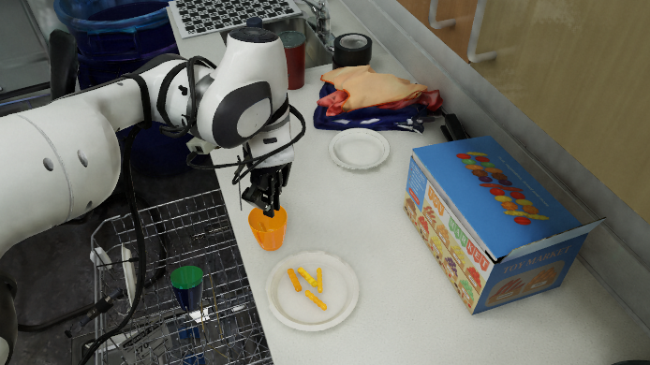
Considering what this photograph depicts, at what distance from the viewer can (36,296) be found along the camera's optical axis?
75.49 inches

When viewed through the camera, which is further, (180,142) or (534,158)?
(180,142)

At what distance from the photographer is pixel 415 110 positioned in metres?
1.256

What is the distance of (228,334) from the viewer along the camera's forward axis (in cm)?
118.7

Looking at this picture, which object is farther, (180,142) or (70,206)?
(180,142)

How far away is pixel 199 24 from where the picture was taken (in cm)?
167.4

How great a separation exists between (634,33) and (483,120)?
816 mm

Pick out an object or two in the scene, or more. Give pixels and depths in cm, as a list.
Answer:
- dishwasher rack [141,349]: 128.8 cm
- white plate [377,149]: 119.0 cm
- crumpled cloth [433,94]: 126.1 cm
- colourful play food box [467,215]: 79.9 cm

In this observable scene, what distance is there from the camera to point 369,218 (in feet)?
3.383

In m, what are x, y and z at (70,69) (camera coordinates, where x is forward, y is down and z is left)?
(1.499, -0.359, 0.810)

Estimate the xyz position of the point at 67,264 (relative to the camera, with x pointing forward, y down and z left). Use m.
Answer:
(2.028, 0.355, 1.114)

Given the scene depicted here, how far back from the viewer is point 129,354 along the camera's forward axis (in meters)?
1.261

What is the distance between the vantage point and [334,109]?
124.1 cm

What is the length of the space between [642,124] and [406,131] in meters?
0.895

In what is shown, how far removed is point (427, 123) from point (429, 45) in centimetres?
22.3

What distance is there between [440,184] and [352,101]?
45.7 cm

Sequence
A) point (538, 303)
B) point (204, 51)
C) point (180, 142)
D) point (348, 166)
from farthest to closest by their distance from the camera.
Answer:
point (180, 142)
point (204, 51)
point (348, 166)
point (538, 303)

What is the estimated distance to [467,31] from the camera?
0.521 meters
